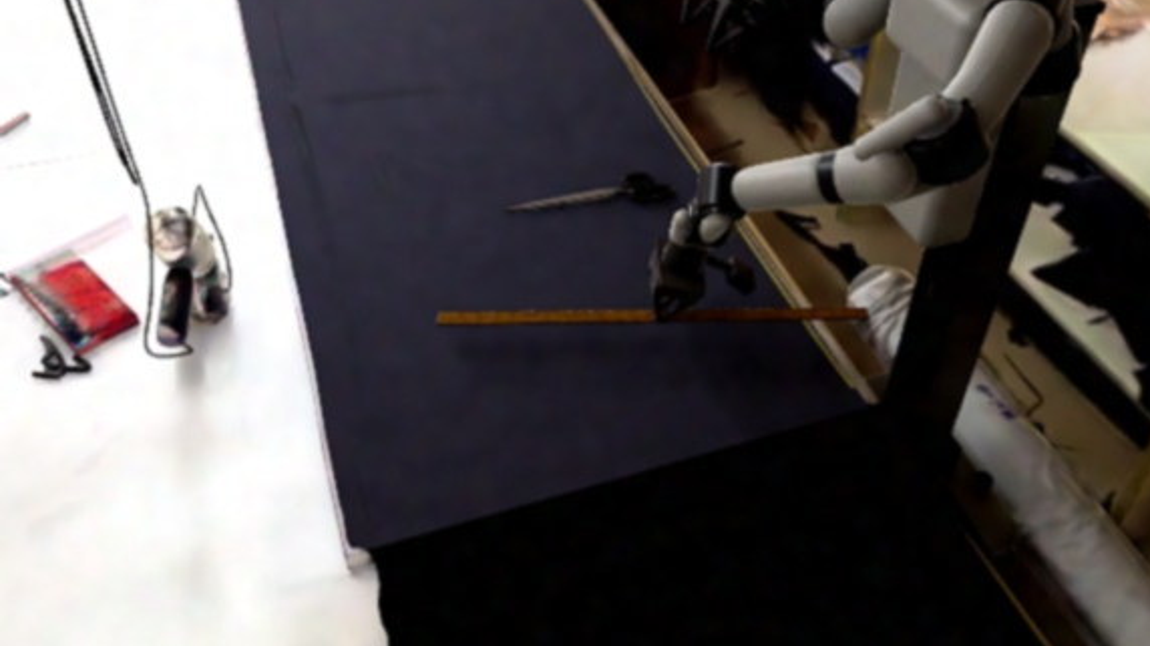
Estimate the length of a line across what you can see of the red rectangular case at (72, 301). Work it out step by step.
Actual size ≈ 10.5 cm
Opposite edges: (49, 323), (100, 277)
Apparent size = √((100 − 49)² + (323 − 277)²) = 69 px
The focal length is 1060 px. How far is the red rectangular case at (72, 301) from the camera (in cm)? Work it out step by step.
Depth = focal length × actual size / apparent size = 1060 × 10.5 / 69 = 161.3 cm
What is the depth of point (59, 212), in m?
1.797
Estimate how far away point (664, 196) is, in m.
1.819
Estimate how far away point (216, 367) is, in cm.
154.7
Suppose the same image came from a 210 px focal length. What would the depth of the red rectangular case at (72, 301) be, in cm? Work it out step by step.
Depth = focal length × actual size / apparent size = 210 × 10.5 / 69 = 32.0 cm
